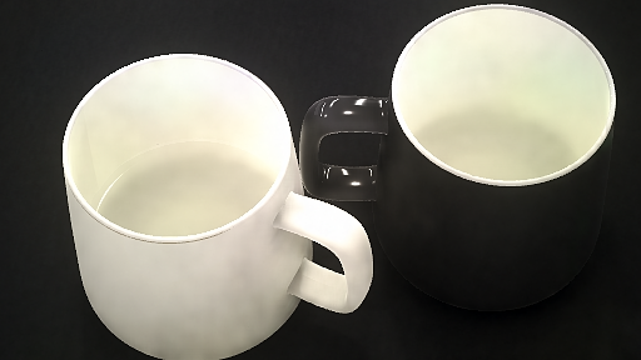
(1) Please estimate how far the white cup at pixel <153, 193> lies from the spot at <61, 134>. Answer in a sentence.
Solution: A straight line from the white cup at pixel <153, 193> to the spot at <61, 134> would be 3.0 inches long.
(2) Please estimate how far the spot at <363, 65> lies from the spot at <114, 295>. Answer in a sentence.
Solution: A straight line from the spot at <363, 65> to the spot at <114, 295> would be 6.9 inches long.
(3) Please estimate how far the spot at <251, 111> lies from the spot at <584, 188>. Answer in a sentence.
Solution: A straight line from the spot at <251, 111> to the spot at <584, 188> would be 5.1 inches long.
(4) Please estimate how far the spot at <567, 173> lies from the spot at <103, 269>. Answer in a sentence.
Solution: A straight line from the spot at <567, 173> to the spot at <103, 269> would be 6.7 inches long.
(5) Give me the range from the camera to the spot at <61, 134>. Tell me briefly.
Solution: The scene depth at the spot at <61, 134> is 24.5 inches.
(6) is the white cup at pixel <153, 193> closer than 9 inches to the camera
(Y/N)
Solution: N
